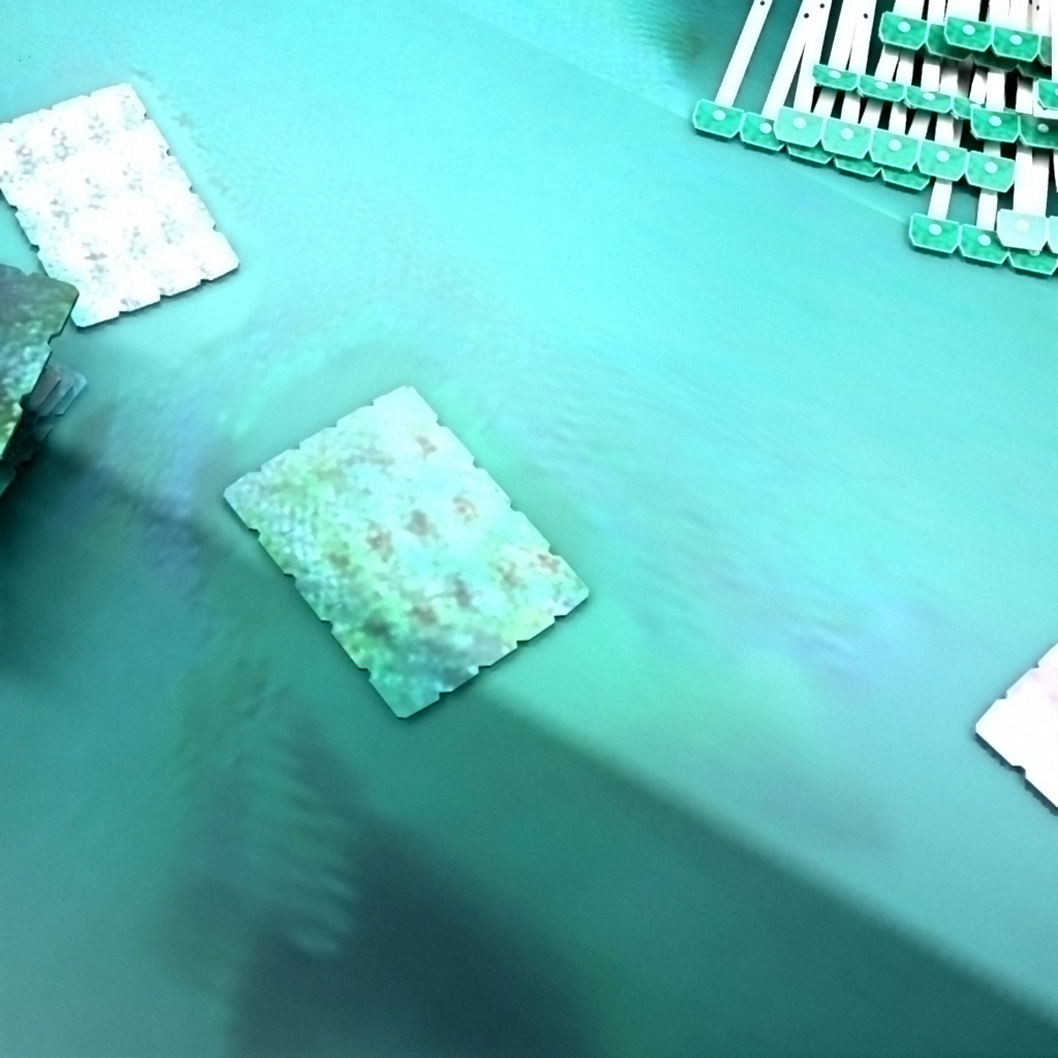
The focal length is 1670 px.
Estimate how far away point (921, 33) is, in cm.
102.2
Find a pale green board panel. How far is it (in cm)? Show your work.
Pixel: (455, 546)
Edges: (316, 615), (491, 477)
Span in pixels = √((491 − 316)² + (615 − 477)²) = 223 px
Physical span ≈ 11.8 cm
Depth = focal length × physical span ÷ span in pixels = 1670 × 11.8 ÷ 223 = 88.4 cm
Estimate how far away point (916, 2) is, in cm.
105.8
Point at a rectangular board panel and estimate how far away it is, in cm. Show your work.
Pixel: (67, 163)
Edges: (31, 245), (178, 164)
Span in pixels = √((178 − 31)² + (245 − 164)²) = 168 px
Physical span ≈ 9.6 cm
Depth = focal length × physical span ÷ span in pixels = 1670 × 9.6 ÷ 168 = 95.4 cm
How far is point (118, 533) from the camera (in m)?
0.831
